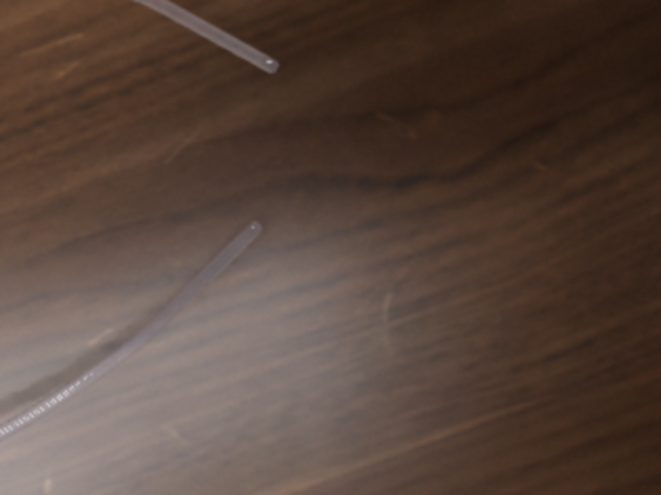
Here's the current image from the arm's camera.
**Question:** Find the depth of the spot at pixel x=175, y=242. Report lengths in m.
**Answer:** 0.317

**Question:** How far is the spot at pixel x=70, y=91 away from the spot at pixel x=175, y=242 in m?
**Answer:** 0.053

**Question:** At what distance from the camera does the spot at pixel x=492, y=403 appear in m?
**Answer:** 0.322

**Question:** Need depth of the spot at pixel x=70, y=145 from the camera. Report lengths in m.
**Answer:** 0.314

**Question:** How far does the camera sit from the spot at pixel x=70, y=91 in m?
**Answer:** 0.314

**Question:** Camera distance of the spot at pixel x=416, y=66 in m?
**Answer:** 0.318

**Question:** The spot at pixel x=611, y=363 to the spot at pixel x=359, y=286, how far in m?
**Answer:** 0.078

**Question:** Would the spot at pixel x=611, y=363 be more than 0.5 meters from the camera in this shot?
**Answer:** No

